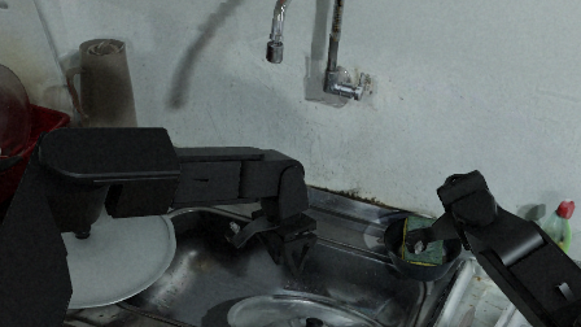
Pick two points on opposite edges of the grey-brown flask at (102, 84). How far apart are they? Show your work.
Real size ≈ 10.9 cm
Opposite edges: (70, 90), (130, 80)
Size in pixels = √((130 − 70)² + (90 − 80)²) = 61 px
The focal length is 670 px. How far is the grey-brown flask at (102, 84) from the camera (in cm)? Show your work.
Distance = focal length × real size ÷ size in pixels = 670 × 10.9 ÷ 61 = 119.7 cm
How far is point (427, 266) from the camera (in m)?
1.218
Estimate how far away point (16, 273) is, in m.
0.724
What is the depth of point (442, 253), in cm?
130.5
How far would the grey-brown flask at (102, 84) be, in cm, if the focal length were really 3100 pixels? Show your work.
Distance = focal length × real size ÷ size in pixels = 3100 × 10.9 ÷ 61 = 553.9 cm
